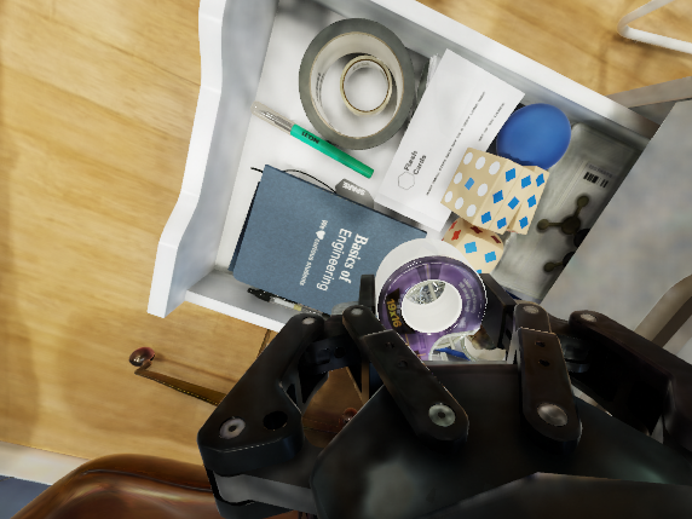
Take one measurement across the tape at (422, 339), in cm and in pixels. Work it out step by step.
Real span: about 5.6 cm
Opposite edges: (387, 254), (467, 334)
Span in pixels = sqrt((467 - 387)^2 + (334 - 254)^2) = 113 px
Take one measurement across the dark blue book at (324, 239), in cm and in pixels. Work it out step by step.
Real span: about 12.9 cm
Opposite edges: (300, 303), (341, 195)
Span in pixels = sqrt((341 - 300)^2 + (303 - 195)^2) = 116 px
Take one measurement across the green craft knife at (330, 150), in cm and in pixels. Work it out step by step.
Real span: about 9.2 cm
Opposite edges: (291, 128), (372, 174)
Span in pixels = sqrt((372 - 291)^2 + (174 - 128)^2) = 93 px
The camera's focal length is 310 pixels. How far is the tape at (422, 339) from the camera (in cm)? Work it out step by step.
Depth = focal length * real span / span in pixels = 310 * 5.6 / 113 = 15.4 cm
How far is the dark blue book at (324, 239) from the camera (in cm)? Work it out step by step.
Depth = focal length * real span / span in pixels = 310 * 12.9 / 116 = 34.5 cm
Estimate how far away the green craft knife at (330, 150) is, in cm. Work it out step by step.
Depth = focal length * real span / span in pixels = 310 * 9.2 / 93 = 30.7 cm
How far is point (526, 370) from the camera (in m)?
0.082
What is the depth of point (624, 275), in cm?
20.9
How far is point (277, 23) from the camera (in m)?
0.284
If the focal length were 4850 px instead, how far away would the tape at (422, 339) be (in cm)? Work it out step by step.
Depth = focal length * real span / span in pixels = 4850 * 5.6 / 113 = 240.4 cm
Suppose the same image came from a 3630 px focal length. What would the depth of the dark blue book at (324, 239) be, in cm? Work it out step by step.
Depth = focal length * real span / span in pixels = 3630 * 12.9 / 116 = 403.7 cm
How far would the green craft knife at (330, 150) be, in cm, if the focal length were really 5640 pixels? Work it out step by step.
Depth = focal length * real span / span in pixels = 5640 * 9.2 / 93 = 557.9 cm
